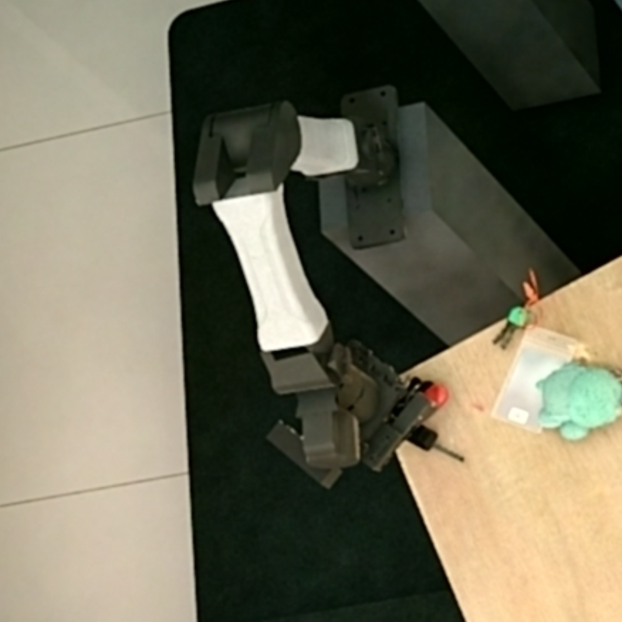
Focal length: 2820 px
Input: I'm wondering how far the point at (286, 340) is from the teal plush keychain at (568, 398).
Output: approx 0.37 m
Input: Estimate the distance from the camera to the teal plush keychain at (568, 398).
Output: 3.19 m from the camera.
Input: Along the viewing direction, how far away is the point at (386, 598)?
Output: Close to 4.07 m.
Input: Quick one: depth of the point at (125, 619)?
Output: Depth: 4.23 m.
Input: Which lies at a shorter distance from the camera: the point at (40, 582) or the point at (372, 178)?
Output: The point at (372, 178) is nearer.
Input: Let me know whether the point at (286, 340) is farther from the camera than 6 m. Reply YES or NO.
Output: NO
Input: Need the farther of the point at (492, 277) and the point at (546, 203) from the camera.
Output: The point at (546, 203) is farther.
